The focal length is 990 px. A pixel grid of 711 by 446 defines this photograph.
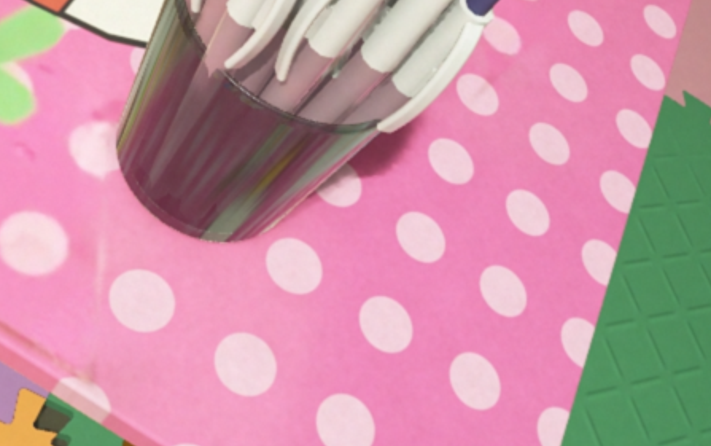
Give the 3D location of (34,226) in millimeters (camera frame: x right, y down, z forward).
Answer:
(-104, 1, 315)

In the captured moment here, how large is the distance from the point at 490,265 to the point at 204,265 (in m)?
0.12

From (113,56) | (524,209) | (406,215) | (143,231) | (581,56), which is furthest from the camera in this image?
(581,56)

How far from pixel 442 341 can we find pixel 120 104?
0.15m

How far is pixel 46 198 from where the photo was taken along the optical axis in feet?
1.06

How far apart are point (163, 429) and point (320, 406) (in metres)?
0.06

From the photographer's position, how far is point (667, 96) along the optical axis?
3.343 ft

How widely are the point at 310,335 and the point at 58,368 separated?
0.09 metres

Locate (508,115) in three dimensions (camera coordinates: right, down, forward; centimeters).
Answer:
(6.9, -4.8, 44.7)

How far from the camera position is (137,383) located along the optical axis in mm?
308

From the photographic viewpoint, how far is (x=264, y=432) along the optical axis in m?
0.32

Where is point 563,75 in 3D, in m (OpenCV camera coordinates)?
(0.100, -0.071, 0.479)

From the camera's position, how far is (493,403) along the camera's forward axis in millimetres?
369

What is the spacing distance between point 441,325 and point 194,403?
0.10m

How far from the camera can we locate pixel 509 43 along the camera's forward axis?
0.47m

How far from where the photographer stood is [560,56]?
48.5cm

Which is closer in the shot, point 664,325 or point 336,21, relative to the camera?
point 336,21

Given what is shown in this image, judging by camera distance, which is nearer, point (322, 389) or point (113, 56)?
point (322, 389)

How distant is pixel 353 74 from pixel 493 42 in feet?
0.71

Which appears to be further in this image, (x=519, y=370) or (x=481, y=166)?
(x=481, y=166)

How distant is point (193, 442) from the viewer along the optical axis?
30.7cm

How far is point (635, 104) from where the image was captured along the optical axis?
19.49 inches

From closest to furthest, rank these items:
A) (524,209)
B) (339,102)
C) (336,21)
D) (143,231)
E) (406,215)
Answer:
(336,21) < (339,102) < (143,231) < (406,215) < (524,209)
